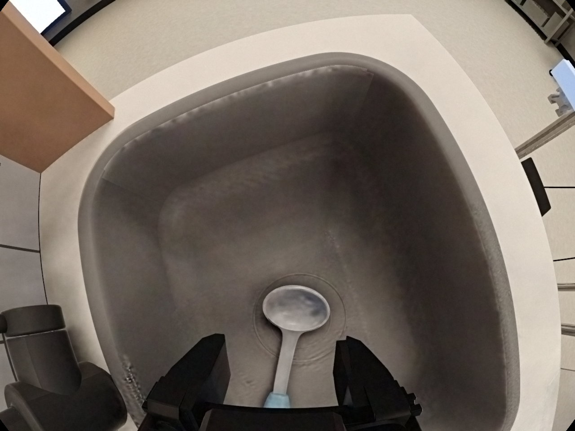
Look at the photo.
<question>what is distance between the point at (178, 233) and the ladle at (306, 312)
Options: 101 millimetres | 60 millimetres</question>
<answer>101 millimetres</answer>
<question>what is distance between the point at (537, 152) and the tap at (49, 313)
Options: 6247 millimetres | 3223 millimetres | 1663 millimetres | 12107 millimetres</question>
<answer>1663 millimetres</answer>
<question>what is distance between the point at (272, 257) and the point at (408, 259)
Options: 19 millimetres | 31 millimetres | 87 millimetres | 52 millimetres</question>
<answer>87 millimetres</answer>
<question>what is distance between the point at (252, 255) and the point at (170, 205)
Options: 113 millimetres | 67 millimetres</question>
<answer>67 millimetres</answer>
<question>What distance is the ladle at (306, 312) from the camera at?
Options: 78 millimetres | 255 millimetres | 43 millimetres | 141 millimetres</question>
<answer>141 millimetres</answer>
<question>For my depth test, please say which of the point at (537, 152) and the tap at (49, 313) is the farther object.
Options: the point at (537, 152) | the tap at (49, 313)</question>
<answer>the point at (537, 152)</answer>
